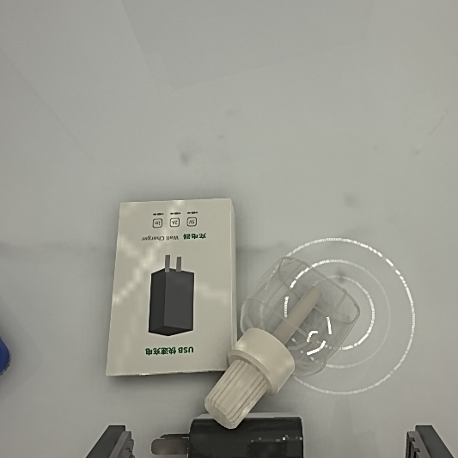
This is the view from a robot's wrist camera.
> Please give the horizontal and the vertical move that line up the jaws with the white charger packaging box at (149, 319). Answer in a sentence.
The lateral and vertical move bringing the gripper in line with the white charger packaging box is 53 mm to the left and 17 mm up.
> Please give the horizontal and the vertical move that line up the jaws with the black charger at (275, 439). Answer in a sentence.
The lateral and vertical move bringing the gripper in line with the black charger at (275, 439) is 1 mm to the right and 16 mm down.
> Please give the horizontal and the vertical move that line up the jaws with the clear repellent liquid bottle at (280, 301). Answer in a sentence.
The lateral and vertical move bringing the gripper in line with the clear repellent liquid bottle at (280, 301) is 3 mm to the right and 27 mm up.
